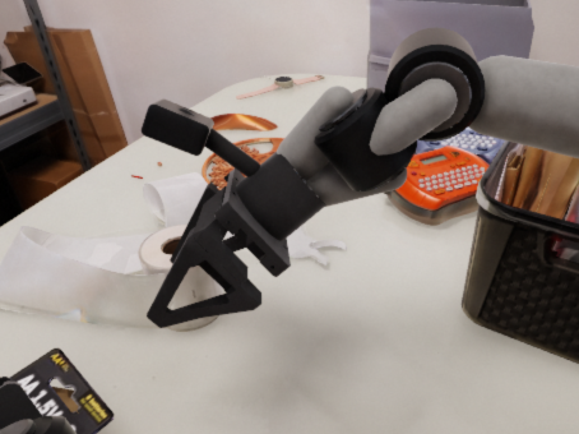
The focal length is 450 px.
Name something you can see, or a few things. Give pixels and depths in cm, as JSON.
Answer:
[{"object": "dark basket", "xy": [575, 309], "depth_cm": 38.6}]

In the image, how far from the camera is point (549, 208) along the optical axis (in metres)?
0.424

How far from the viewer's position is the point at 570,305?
0.387 metres

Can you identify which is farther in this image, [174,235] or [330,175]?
[174,235]

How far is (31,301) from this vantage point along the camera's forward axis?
516 mm

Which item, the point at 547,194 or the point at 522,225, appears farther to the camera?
the point at 547,194

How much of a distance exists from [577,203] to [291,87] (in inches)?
31.95

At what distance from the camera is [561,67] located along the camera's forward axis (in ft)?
0.919

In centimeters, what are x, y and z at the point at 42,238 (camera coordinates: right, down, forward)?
(-30.6, 2.6, 59.5)

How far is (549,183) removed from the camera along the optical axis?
438mm

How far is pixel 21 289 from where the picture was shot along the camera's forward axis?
515mm

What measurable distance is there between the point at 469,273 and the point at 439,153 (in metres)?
0.270

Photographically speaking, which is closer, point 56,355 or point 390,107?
point 390,107

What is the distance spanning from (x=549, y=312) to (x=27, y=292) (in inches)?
21.02

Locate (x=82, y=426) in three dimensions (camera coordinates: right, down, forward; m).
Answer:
(-0.145, 0.148, 0.332)

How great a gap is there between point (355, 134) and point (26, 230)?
0.457m

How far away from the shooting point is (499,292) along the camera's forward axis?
424 millimetres

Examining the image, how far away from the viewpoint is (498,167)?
1.456 ft
